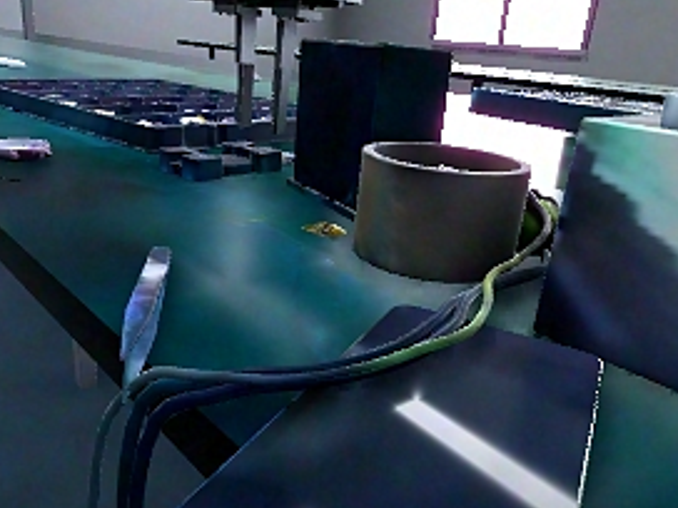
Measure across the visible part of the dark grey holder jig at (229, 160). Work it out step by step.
Physical size: about 9.7 cm
Edges: (160, 166), (281, 156)
Size in the image = sqrt((281 - 160)^2 + (166 - 156)^2) = 121 px
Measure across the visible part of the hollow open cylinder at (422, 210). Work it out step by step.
Physical size: about 8.1 cm
Edges: (356, 202), (520, 222)
Size in the image = sqrt((520 - 356)^2 + (222 - 202)^2) = 165 px
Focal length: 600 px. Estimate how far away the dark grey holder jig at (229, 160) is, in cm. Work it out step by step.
Distance = focal length * physical size / size in the image = 600 * 9.7 / 121 = 48.1 cm
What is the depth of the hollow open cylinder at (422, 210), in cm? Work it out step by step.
Distance = focal length * physical size / size in the image = 600 * 8.1 / 165 = 29.5 cm
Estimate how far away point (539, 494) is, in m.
0.143
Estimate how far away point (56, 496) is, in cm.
115.8
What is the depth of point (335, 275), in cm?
29.2
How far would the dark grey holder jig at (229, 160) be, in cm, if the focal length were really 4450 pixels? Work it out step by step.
Distance = focal length * physical size / size in the image = 4450 * 9.7 / 121 = 356.7 cm
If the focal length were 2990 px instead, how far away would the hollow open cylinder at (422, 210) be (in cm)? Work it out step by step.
Distance = focal length * physical size / size in the image = 2990 * 8.1 / 165 = 146.8 cm
